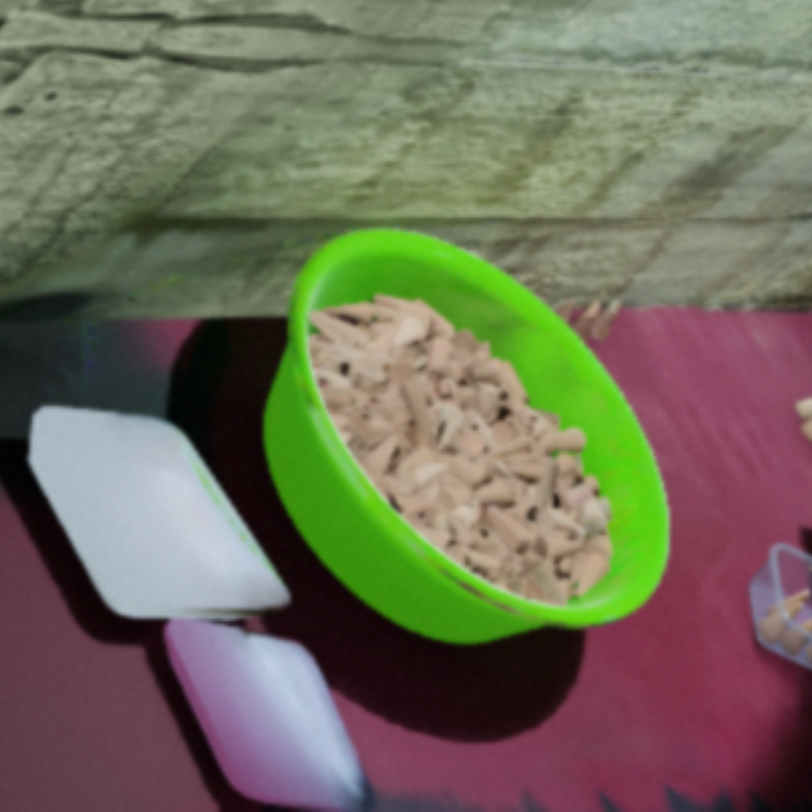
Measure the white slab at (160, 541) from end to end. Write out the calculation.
Real size ~ 14.8 cm
Edges: (72, 408), (211, 618)
Apparent size = sqrt((211 - 72)**2 + (618 - 408)**2) = 252 px
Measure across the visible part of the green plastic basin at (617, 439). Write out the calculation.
Real size ~ 28.4 cm
Edges: (293, 293), (618, 618)
Apparent size = sqrt((618 - 293)**2 + (618 - 293)**2) = 460 px
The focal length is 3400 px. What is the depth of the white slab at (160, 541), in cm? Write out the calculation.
Distance from the camera = focal length * real size / apparent size = 3400 * 14.8 / 252 = 199.7 cm
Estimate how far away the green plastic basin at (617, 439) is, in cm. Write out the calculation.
Distance from the camera = focal length * real size / apparent size = 3400 * 28.4 / 460 = 209.9 cm
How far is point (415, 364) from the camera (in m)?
2.192
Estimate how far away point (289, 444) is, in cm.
209.6
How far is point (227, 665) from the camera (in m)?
1.971
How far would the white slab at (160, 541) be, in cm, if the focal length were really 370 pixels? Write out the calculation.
Distance from the camera = focal length * real size / apparent size = 370 * 14.8 / 252 = 21.7 cm
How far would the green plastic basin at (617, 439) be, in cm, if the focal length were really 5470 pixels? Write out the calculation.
Distance from the camera = focal length * real size / apparent size = 5470 * 28.4 / 460 = 337.7 cm
